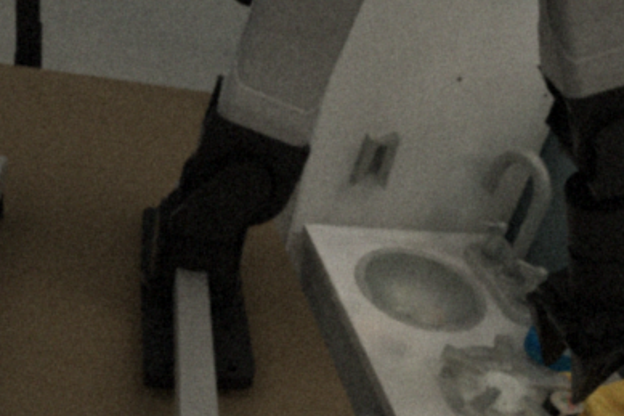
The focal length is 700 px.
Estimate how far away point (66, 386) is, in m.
0.423
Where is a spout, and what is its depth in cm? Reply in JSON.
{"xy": [528, 154], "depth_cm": 80.0}
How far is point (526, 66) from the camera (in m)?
0.827
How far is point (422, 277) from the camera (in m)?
0.879
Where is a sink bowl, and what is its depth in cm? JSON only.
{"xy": [448, 304], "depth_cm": 86.5}
